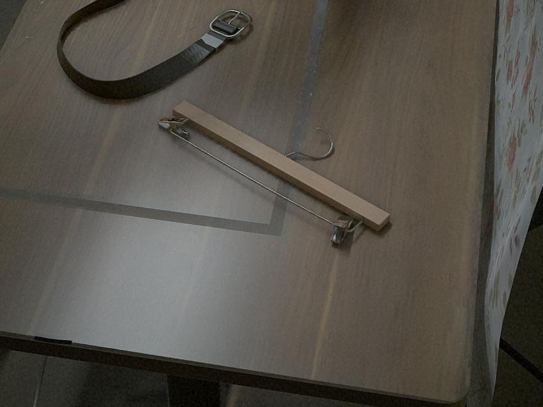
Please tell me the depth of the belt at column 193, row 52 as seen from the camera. 1.76 meters
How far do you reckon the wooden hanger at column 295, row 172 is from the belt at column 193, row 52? 0.29 meters
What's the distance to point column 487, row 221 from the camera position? 1.65 meters
